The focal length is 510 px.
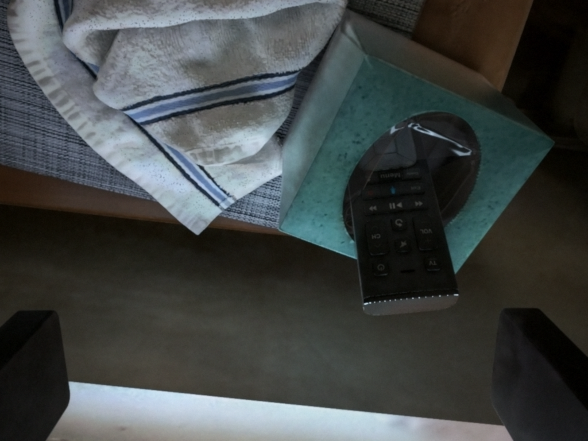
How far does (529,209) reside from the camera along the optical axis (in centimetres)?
76.1

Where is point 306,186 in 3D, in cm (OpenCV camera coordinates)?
(0.7, -1.8, 28.1)

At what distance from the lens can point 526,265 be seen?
62.7 cm

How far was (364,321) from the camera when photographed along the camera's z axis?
49.8 cm

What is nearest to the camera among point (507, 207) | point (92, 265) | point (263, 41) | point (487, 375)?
point (263, 41)

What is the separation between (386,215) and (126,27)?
20.5 centimetres

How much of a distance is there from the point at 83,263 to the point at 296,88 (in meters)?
0.284

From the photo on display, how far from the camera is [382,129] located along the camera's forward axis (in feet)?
0.862

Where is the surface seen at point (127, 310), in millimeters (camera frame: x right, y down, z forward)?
(-150, 82, 464)

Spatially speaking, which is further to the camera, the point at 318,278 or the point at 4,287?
the point at 318,278

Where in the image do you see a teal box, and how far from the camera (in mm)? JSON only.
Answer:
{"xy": [321, 156], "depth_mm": 271}

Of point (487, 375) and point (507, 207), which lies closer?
point (487, 375)

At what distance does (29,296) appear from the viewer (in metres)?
0.461

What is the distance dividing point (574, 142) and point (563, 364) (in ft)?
3.558

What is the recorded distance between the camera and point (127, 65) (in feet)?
1.140

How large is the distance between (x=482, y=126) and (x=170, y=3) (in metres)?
0.202

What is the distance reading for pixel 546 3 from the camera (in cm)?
92.2

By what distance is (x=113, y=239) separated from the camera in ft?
1.810
